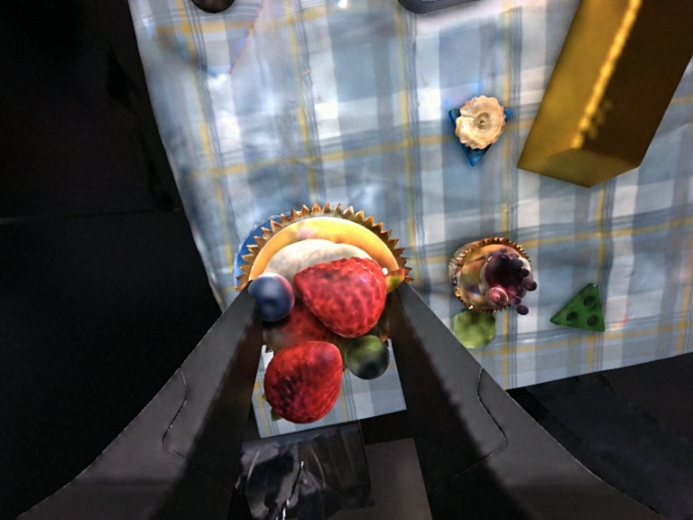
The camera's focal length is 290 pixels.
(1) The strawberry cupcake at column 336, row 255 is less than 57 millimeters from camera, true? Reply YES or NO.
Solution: NO.
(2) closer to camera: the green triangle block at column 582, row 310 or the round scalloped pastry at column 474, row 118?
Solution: The round scalloped pastry.
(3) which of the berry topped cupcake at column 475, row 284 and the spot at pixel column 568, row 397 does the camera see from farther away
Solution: The spot at pixel column 568, row 397.
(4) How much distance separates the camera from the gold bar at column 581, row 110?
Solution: 237 millimeters.
